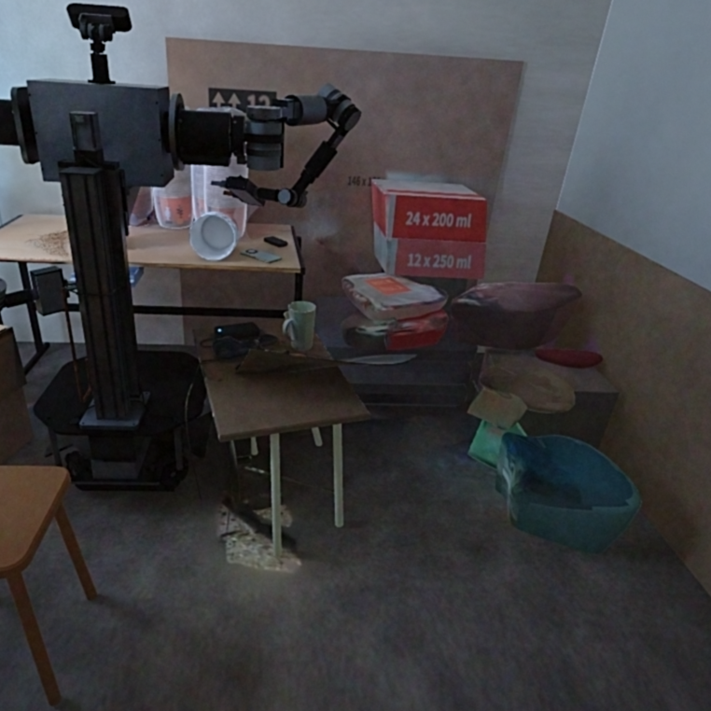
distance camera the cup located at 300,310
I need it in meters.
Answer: 1.81 m
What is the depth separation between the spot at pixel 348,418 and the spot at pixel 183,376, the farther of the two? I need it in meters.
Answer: 0.36 m
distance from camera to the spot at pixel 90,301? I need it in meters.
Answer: 1.39 m
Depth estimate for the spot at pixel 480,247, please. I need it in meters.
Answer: 2.29 m
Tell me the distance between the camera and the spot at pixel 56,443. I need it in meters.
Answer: 1.61 m
